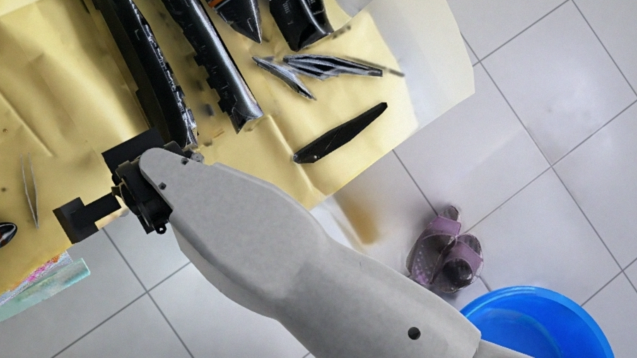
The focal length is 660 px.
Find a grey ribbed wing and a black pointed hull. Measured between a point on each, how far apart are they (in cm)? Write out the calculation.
Grey ribbed wing: pixel (324, 66), depth ≈ 97.9 cm
Black pointed hull: pixel (240, 9), depth ≈ 91.5 cm
Offset across the image ≈ 13.3 cm
Depth offset = 97.9 - 91.5 = 6.4 cm
Straight-line distance = sqrt(offset across the image^2 + depth offset^2) = sqrt(13.3^2 + 6.4^2) = 14.8 cm
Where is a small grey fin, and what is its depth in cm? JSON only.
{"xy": [275, 71], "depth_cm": 95.4}
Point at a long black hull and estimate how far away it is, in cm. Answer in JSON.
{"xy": [154, 80], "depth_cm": 87.4}
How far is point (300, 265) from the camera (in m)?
0.560
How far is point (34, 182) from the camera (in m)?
0.820
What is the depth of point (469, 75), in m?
1.094
